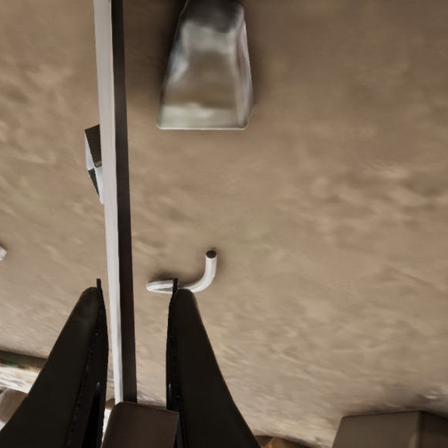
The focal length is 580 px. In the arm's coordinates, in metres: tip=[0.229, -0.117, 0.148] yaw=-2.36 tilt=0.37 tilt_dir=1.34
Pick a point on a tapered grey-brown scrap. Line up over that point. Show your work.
Tapered grey-brown scrap: pixel (208, 94)
Going straight down, the gripper lands: above the image
Offset right in the image ≈ -0.012 m
Offset up in the image ≈ -0.046 m
Image right, in the arm's axes = (cos(yaw), sin(yaw)) = (cos(-2.36), sin(-2.36)) = (-0.710, -0.704)
Image up, in the arm's axes = (-sin(yaw), cos(yaw)) = (0.704, -0.710)
Move = offset right * image right + offset up * image up = -0.012 * (-0.710, -0.704) + (-0.046) * (0.704, -0.710) = (-0.024, 0.041) m
New position = tip + move = (0.229, -0.117) + (-0.024, 0.041) = (0.205, -0.076) m
Distance to move = sqrt((-0.024)^2 + 0.041^2) = 0.048 m
Lined up to begin with (within 0.02 m)? 0.048 >= 0.02, so no
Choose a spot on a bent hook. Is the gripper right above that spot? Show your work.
Bent hook: pixel (210, 260)
Going straight down, the gripper lands: above the image
Offset right in the image ≈ -0.001 m
Offset up in the image ≈ -0.185 m
Image right, in the arm's axes = (cos(yaw), sin(yaw)) = (cos(-2.36), sin(-2.36)) = (-0.710, -0.704)
Image up, in the arm's axes = (-sin(yaw), cos(yaw)) = (0.704, -0.710)
Move = offset right * image right + offset up * image up = -0.001 * (-0.710, -0.704) + (-0.185) * (0.704, -0.710) = (-0.130, 0.132) m
New position = tip + move = (0.229, -0.117) + (-0.130, 0.132) = (0.099, 0.015) m
Distance to move = sqrt((-0.130)^2 + 0.132^2) = 0.185 m
Lined up (within 0.02 m)? 0.185 >= 0.02, so no
